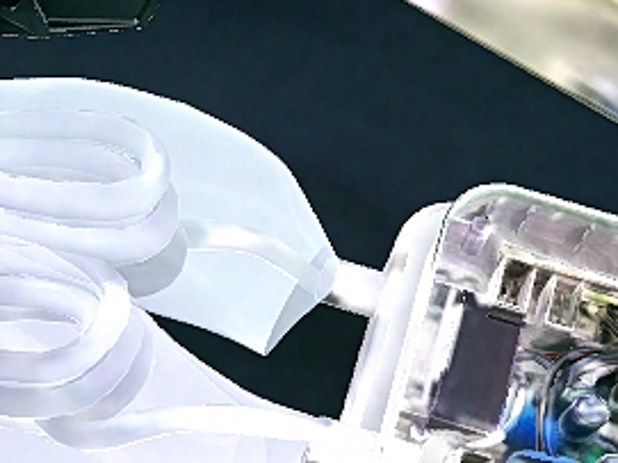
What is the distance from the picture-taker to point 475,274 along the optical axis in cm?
41.2

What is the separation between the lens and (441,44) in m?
0.521

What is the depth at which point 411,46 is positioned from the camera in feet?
1.704

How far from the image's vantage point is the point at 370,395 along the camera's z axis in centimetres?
40.4

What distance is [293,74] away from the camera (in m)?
0.510

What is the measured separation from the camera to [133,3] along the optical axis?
26.3cm
